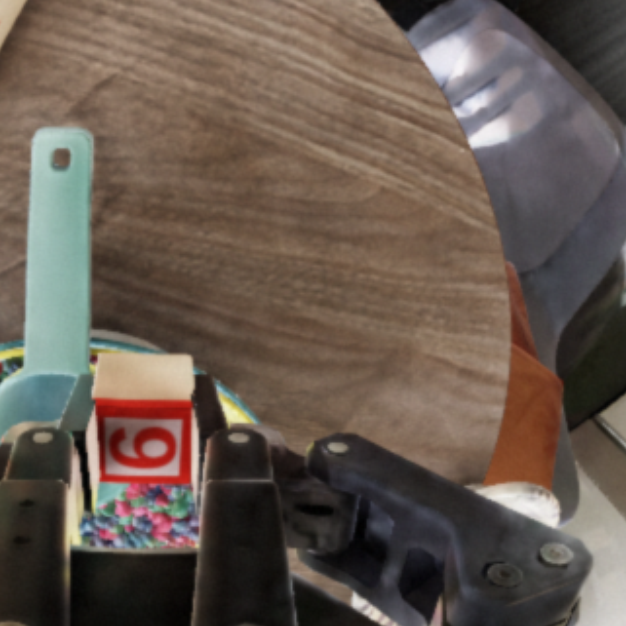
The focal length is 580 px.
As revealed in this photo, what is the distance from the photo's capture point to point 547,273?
1.195m

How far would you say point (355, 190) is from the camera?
274 mm

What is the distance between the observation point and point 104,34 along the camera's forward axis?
0.212 m

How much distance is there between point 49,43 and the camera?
0.679 feet

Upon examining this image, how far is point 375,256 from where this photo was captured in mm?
292

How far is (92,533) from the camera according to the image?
0.880 ft

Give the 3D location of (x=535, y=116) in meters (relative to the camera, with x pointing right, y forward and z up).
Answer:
(0.430, 0.998, 0.339)

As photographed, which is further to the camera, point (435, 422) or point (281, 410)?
point (435, 422)

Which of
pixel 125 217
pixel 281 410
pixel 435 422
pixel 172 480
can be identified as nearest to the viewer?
pixel 172 480

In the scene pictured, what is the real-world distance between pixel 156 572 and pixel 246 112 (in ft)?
0.689

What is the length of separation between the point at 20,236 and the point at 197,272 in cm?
8.5

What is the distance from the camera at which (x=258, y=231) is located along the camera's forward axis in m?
0.269

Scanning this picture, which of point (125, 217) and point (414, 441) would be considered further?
point (414, 441)

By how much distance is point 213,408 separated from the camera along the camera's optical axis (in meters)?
0.130

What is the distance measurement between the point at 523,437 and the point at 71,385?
754 millimetres

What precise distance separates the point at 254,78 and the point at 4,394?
169 millimetres

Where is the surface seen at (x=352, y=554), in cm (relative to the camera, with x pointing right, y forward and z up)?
(1.0, 11.2, -4.9)
